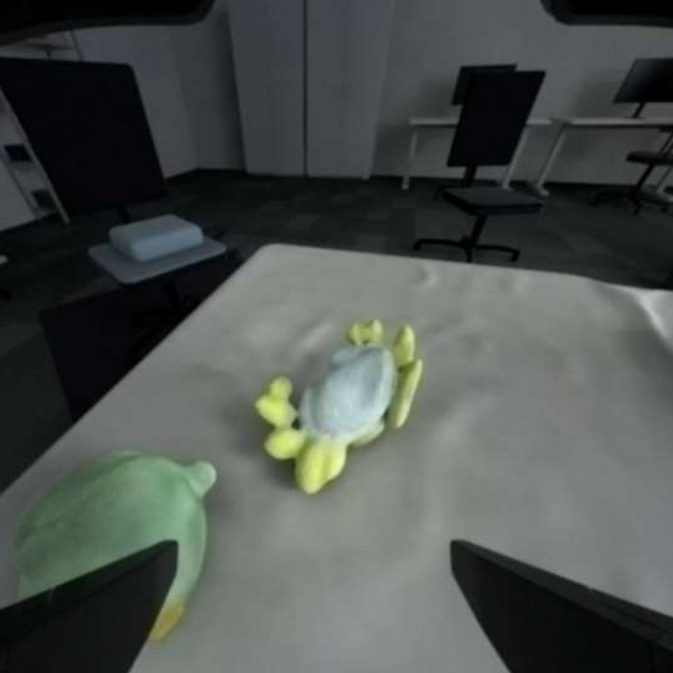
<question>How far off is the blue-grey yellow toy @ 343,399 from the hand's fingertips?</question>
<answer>104 millimeters</answer>
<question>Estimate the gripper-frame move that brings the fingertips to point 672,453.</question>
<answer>268 millimeters to the right, 8 millimeters up and 118 millimeters forward</answer>
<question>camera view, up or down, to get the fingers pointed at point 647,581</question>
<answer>Down</answer>
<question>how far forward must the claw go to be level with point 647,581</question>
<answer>69 millimeters</answer>
